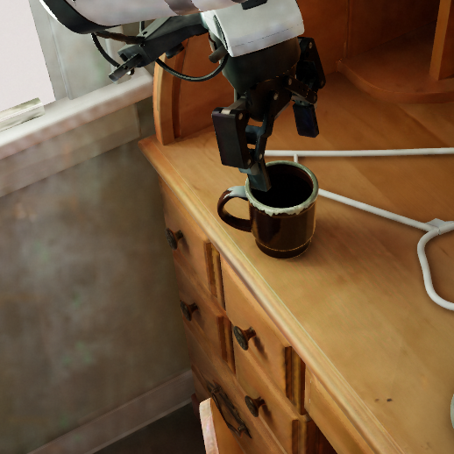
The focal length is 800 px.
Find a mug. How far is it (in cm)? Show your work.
Pixel: (284, 202)
Edges: (253, 235), (307, 167)
Apparent span = √((307 - 253)² + (235 - 167)²) = 87 px
Physical span ≈ 9.3 cm
Depth = focal length · physical span / apparent span = 800 · 9.3 / 87 = 85.5 cm
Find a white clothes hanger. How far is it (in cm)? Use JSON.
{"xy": [440, 227], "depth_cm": 87.3}
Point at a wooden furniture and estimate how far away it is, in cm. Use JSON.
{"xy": [220, 433], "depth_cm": 70.9}
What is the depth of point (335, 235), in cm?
89.4
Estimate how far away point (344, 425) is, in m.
0.795
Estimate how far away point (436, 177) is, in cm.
93.4
